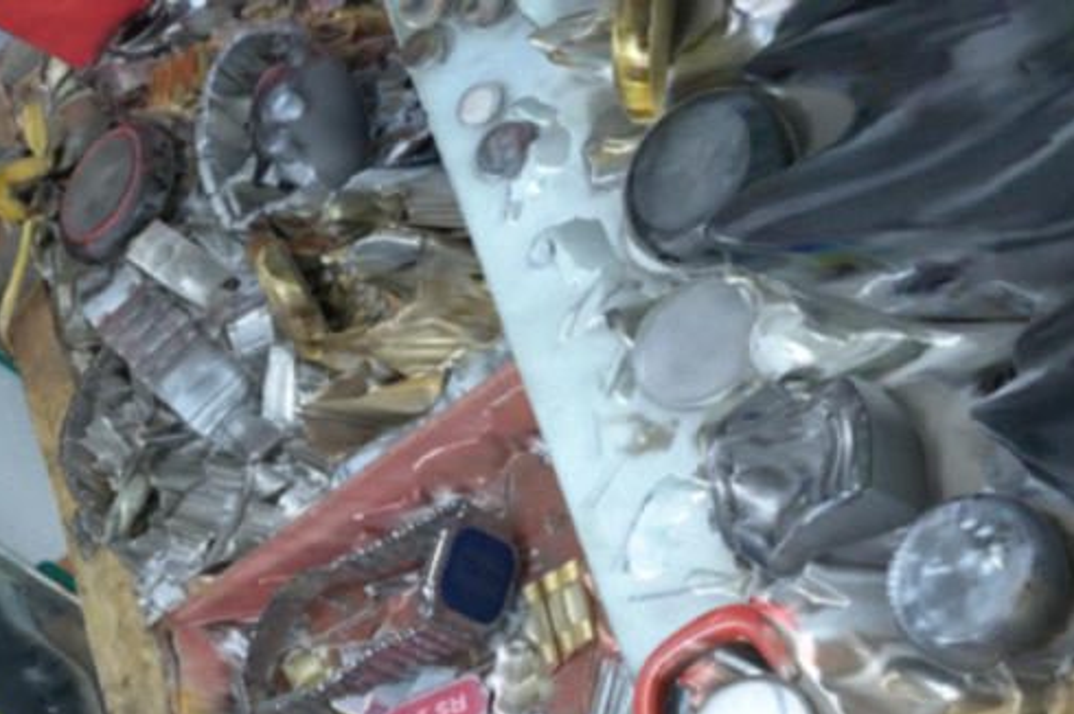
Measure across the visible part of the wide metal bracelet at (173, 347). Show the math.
Physical size ≈ 2.6 cm
Endpoints: (142, 379), (194, 327)
Size in the image = sqrt((194 - 142)^2 + (379 - 327)^2) = 74 px
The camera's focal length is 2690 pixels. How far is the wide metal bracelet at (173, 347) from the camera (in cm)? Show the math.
Distance from the camera = focal length * physical size / size in the image = 2690 * 2.6 / 74 = 94.5 cm
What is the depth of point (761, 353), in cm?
72.1
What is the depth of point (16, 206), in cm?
99.2
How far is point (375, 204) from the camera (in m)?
0.897
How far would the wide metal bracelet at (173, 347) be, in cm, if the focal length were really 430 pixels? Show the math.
Distance from the camera = focal length * physical size / size in the image = 430 * 2.6 / 74 = 15.1 cm
